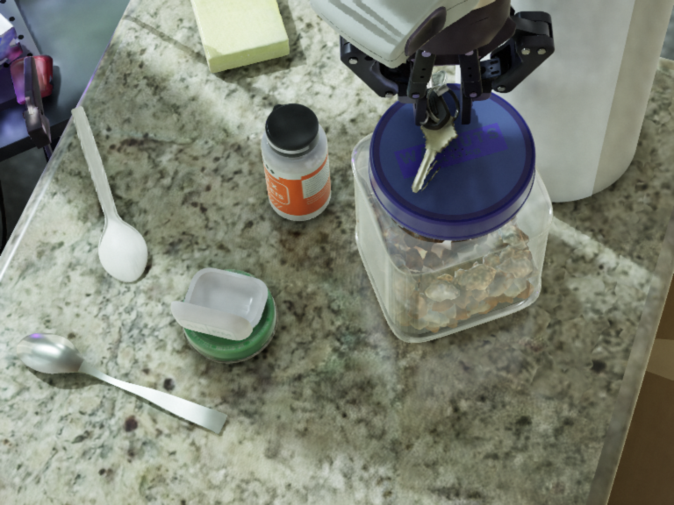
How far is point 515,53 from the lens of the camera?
3.353ft

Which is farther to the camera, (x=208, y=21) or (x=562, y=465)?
(x=208, y=21)

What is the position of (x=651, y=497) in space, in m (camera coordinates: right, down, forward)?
(0.245, 0.191, 1.254)

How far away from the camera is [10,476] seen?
1183mm

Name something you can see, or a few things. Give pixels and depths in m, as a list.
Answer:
- metal spoon (50, 355): 1.208 m
- small keys (439, 110): 1.078 m
- small white case (223, 315): 1.159 m
- pill bottle (284, 175): 1.210 m

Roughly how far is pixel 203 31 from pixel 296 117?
7.30 inches

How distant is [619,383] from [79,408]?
404 millimetres

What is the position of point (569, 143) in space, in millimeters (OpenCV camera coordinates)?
(172, -81, 1191)

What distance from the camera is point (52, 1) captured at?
1667 millimetres

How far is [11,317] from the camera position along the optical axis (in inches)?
48.95

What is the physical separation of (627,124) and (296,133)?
0.25m

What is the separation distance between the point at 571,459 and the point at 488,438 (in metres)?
0.06

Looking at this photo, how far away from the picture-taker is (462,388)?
1202mm

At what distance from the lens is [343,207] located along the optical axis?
1278 millimetres

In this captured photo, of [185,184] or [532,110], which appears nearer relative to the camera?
[532,110]

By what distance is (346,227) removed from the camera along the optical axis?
4.166ft

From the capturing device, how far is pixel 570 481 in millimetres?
1165

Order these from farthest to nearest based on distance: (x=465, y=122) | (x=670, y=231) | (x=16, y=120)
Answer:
(x=16, y=120) > (x=670, y=231) > (x=465, y=122)
